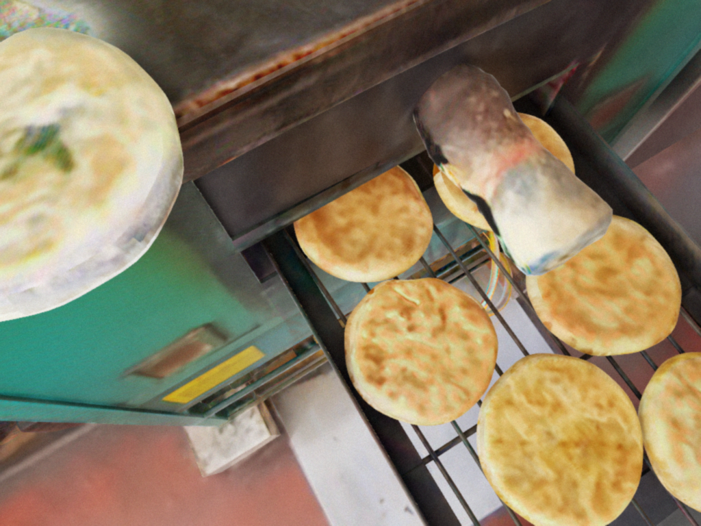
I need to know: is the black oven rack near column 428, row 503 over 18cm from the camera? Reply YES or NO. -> YES
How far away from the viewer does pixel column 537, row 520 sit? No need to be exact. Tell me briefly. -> 33cm, roughly.
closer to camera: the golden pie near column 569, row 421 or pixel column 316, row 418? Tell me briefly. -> The golden pie near column 569, row 421 is closer.
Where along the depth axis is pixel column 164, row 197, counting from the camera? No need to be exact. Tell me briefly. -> Its depth is about 18cm.
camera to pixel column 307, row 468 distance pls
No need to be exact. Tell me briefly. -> I'd say 99cm.
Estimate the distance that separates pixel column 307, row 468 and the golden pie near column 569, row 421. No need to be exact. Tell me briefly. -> 76cm
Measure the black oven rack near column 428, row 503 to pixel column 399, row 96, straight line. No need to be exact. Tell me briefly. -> Roughly 29cm in a straight line.
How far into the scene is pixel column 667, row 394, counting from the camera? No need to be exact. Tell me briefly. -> Its depth is about 35cm.
